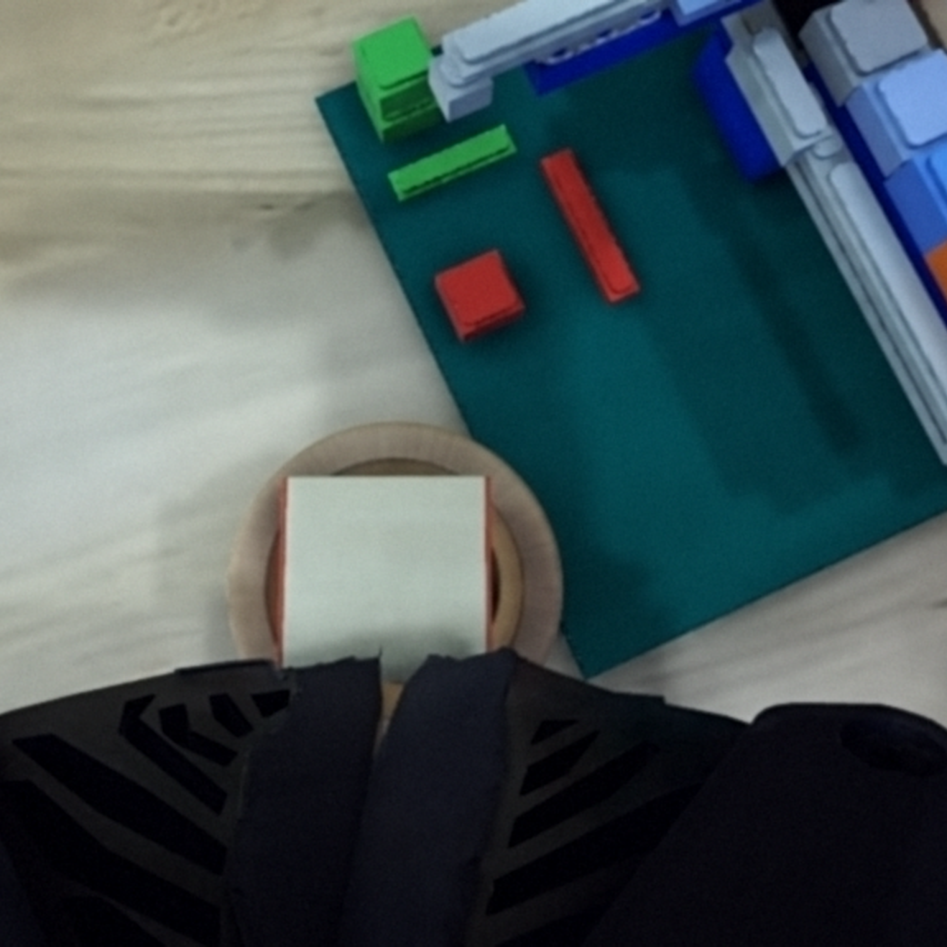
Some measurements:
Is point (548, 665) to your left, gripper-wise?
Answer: No
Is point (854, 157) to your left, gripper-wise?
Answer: No
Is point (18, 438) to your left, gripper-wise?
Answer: Yes
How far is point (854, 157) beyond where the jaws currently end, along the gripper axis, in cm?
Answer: About 7.2 centimetres.
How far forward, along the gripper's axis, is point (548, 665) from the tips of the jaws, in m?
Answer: 0.082 metres ahead.
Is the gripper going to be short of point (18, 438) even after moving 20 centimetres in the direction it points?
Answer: No
